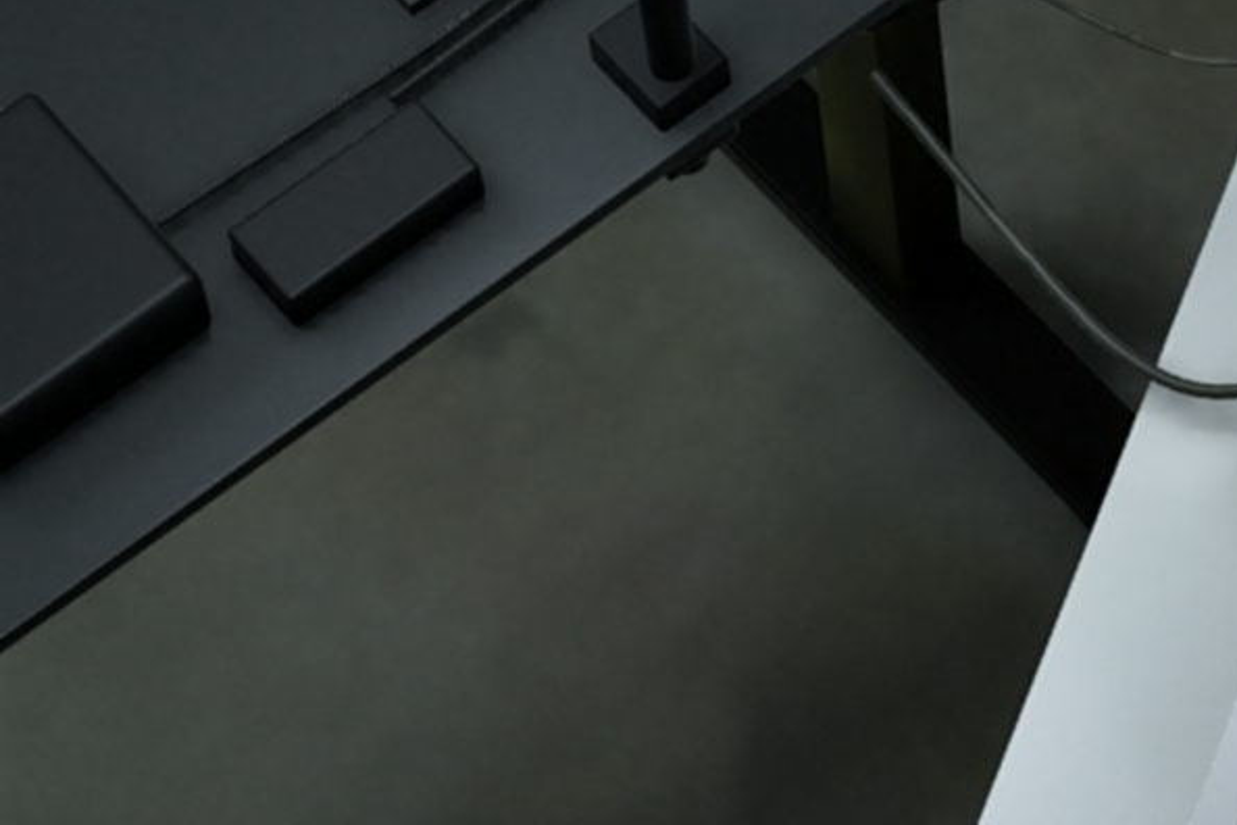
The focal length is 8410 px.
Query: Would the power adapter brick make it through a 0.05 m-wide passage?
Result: No
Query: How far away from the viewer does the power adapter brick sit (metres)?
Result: 4.53 m
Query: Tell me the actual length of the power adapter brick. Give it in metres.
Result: 0.13 m
